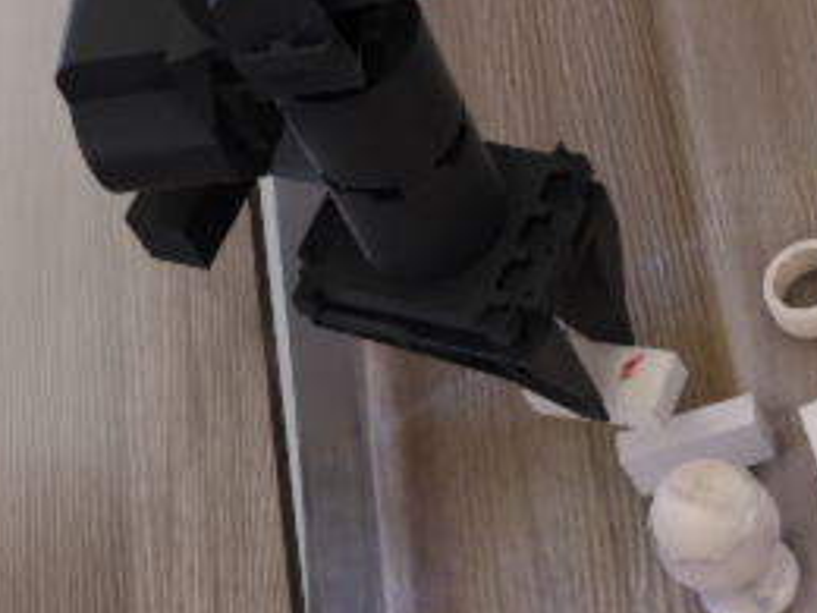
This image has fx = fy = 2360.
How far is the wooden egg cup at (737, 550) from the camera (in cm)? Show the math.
Real size ≈ 4.3 cm
Edges: (688, 585), (778, 522)
Apparent size = sqrt((778 - 688)^2 + (585 - 522)^2) = 110 px
Distance from the camera = focal length * real size / apparent size = 2360 * 4.3 / 110 = 92.3 cm
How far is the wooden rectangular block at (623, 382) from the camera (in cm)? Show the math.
Real size ≈ 3.1 cm
Edges: (618, 424), (629, 346)
Apparent size = sqrt((629 - 618)^2 + (424 - 346)^2) = 79 px
Distance from the camera = focal length * real size / apparent size = 2360 * 3.1 / 79 = 92.6 cm
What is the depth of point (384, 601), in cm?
101.9
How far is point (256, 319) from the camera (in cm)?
93.4
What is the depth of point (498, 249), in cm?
85.5
